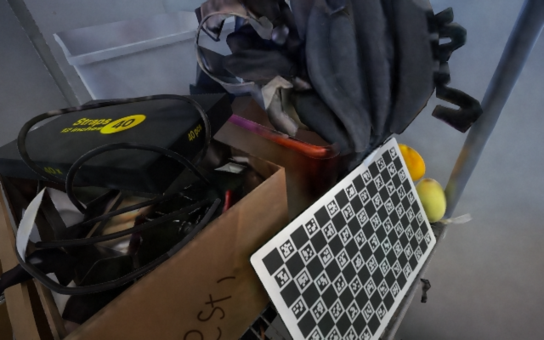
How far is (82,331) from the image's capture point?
155mm

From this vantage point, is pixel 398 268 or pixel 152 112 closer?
pixel 152 112

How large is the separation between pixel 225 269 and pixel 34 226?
0.183 metres

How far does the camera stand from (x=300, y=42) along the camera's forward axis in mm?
383

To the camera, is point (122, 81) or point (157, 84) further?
point (157, 84)

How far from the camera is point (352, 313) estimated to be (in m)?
0.291

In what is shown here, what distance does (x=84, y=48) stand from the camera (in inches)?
29.90

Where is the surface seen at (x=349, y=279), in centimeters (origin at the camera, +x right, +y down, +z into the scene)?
(9.5, 13.3, 29.5)

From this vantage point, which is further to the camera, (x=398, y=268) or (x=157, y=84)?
(x=157, y=84)

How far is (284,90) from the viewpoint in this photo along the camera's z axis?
1.367ft

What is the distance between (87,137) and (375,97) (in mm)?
335

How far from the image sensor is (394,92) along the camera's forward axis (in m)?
0.295

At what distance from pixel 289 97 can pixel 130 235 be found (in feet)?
1.003

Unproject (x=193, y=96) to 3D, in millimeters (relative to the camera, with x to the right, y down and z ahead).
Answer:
(-105, -98, 324)

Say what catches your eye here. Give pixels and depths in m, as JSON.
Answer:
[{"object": "white strip", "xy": [28, 231], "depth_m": 0.180}, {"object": "black cables", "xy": [176, 213], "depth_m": 0.229}, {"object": "checkered calibration board", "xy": [315, 291], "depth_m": 0.265}]

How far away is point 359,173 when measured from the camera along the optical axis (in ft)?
1.080

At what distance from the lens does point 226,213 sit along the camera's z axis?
0.225 metres

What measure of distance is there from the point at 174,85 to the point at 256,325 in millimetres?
561
